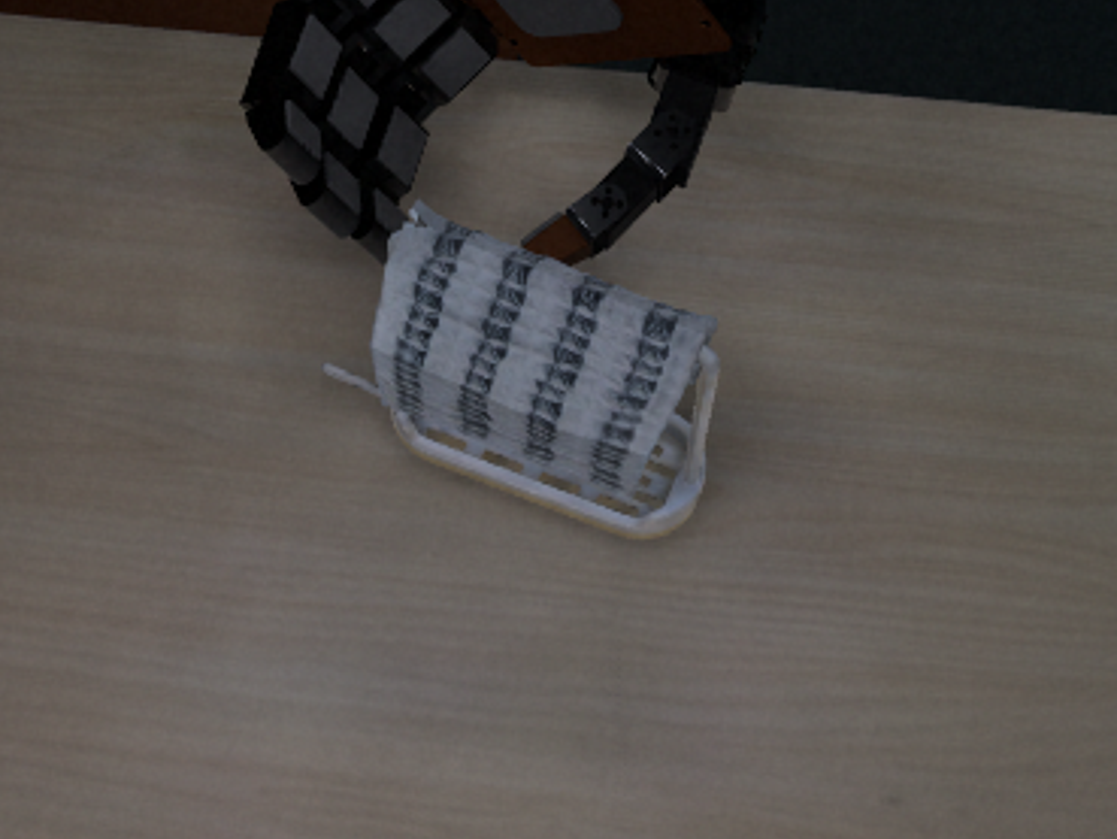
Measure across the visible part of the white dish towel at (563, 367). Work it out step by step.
True size ~ 14.0 cm
Opposite edges: (381, 295), (674, 411)
Size in pixels = sqrt((674 - 381)**2 + (411 - 295)**2) = 315 px
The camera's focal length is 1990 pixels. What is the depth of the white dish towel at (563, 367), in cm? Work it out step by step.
Distance = focal length * true size / size in pixels = 1990 * 14.0 / 315 = 88.4 cm
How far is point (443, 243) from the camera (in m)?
0.863
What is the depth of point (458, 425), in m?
0.963
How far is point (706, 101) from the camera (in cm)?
96.4
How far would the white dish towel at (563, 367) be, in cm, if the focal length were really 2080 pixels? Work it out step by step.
Distance = focal length * true size / size in pixels = 2080 * 14.0 / 315 = 92.4 cm
